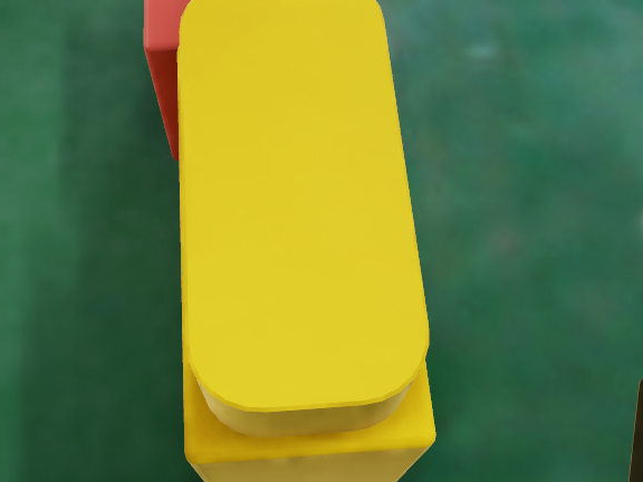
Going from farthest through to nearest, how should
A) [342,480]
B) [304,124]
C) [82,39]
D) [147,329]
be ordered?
1. [82,39]
2. [147,329]
3. [342,480]
4. [304,124]

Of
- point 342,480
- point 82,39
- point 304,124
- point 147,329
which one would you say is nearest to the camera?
point 304,124

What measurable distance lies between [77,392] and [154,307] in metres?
0.020

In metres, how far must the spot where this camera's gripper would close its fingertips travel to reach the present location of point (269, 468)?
0.025

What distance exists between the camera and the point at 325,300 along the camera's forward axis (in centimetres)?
9.0

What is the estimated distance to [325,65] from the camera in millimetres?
102

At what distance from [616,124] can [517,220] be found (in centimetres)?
3.1

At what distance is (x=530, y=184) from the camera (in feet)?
0.526

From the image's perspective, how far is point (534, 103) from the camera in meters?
0.168

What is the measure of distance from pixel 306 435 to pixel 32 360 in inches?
2.60

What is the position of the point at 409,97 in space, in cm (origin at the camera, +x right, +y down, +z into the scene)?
(1.8, -3.0, 16.7)

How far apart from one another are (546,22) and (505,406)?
0.279ft

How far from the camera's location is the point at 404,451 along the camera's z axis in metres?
0.102

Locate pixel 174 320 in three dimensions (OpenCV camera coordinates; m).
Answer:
(-0.027, 0.015, 0.146)

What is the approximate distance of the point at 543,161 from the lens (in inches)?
6.39

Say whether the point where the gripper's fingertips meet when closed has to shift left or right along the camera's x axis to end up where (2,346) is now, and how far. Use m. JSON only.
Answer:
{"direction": "left", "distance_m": 0.053}

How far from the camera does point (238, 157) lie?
96mm

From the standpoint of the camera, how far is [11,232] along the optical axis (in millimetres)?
152

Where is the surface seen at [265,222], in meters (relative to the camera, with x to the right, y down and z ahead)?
(-0.007, -0.002, 0.093)

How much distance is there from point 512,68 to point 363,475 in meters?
0.094

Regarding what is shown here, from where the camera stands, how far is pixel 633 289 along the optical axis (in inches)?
5.99

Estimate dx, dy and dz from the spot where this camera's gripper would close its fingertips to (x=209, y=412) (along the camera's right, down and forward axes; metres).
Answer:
(-0.009, -0.001, 0.017)

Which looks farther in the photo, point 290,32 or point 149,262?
point 149,262

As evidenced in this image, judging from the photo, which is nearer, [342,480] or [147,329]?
[342,480]

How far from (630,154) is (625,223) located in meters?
0.016

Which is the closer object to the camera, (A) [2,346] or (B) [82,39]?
(A) [2,346]
